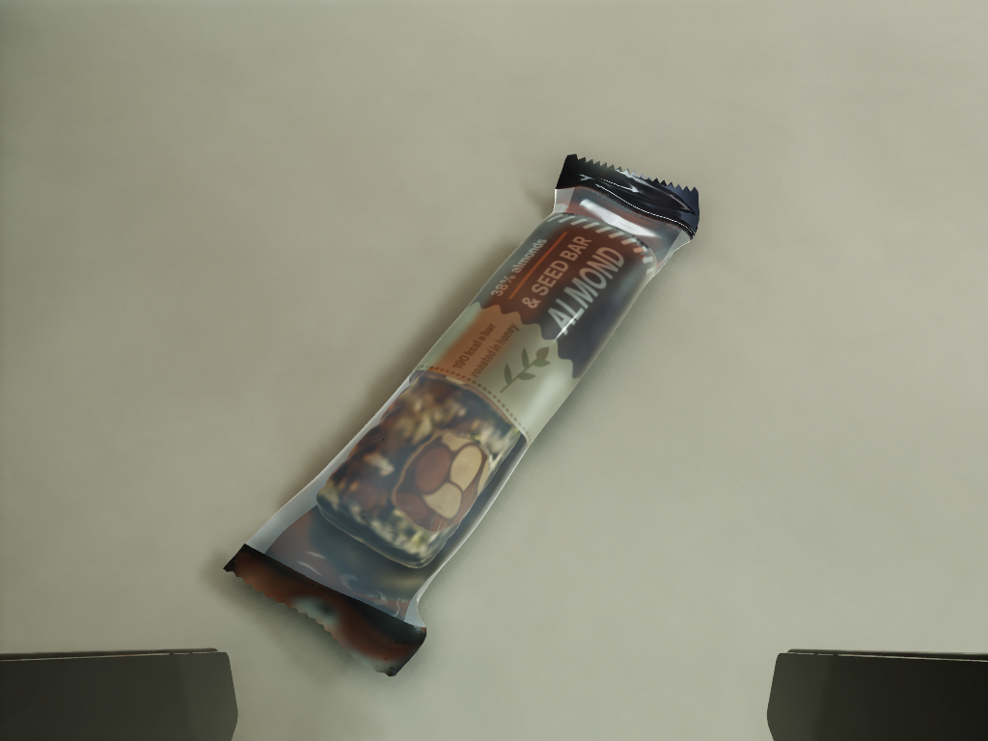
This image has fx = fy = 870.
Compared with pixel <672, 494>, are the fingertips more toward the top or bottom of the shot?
Bottom
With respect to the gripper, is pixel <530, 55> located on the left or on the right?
Right
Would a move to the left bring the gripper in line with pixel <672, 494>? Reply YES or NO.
NO
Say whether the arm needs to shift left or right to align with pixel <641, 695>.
Right
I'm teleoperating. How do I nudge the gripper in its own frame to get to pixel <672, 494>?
Right by 1.6 inches, down by 1.2 inches, forward by 3.6 inches
